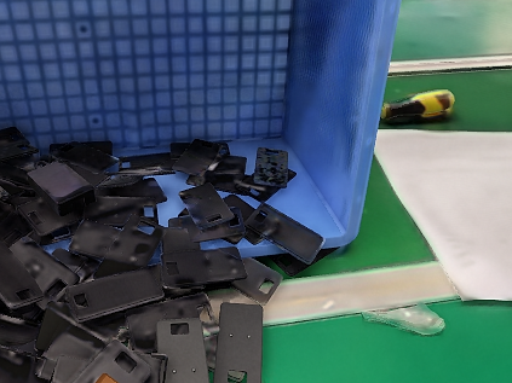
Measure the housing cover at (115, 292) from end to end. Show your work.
Real span ≈ 6.7 cm
Endpoints: (70, 306), (157, 280)
Span in the image = √((157 - 70)² + (306 - 280)²) = 91 px
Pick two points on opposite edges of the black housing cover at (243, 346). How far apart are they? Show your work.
Real span ≈ 3.5 cm
Endpoints: (216, 344), (262, 348)
Span in the image = √((262 - 216)² + (348 - 344)²) = 46 px
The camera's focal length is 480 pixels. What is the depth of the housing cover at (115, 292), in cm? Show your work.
Depth = focal length · real span / span in the image = 480 · 6.7 / 91 = 35.3 cm
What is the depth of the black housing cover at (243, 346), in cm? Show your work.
Depth = focal length · real span / span in the image = 480 · 3.5 / 46 = 36.5 cm
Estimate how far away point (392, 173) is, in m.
0.568
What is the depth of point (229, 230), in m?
0.424
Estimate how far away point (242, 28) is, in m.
0.510
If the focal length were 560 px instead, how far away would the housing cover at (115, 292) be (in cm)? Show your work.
Depth = focal length · real span / span in the image = 560 · 6.7 / 91 = 41.2 cm
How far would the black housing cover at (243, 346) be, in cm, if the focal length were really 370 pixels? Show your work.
Depth = focal length · real span / span in the image = 370 · 3.5 / 46 = 28.2 cm
